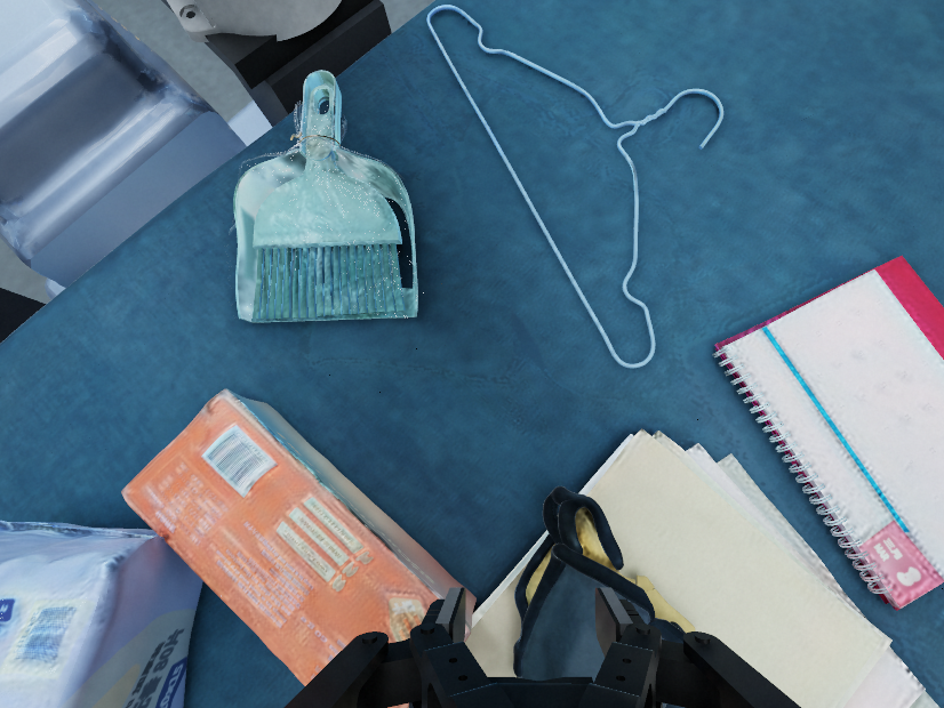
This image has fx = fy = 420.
### Work out how far the orange box at (277, 519) is from the camera's viewpoint.
26.4 cm

### how far left-right is the orange box at (277, 519) relative to the hand
15.6 cm left

### What is the distance that the fingertips are from the green dustpan at (333, 256)?
29.2 cm

### The distance from the gripper fingertips to the spot at pixel (255, 548) is what?
18.3 cm

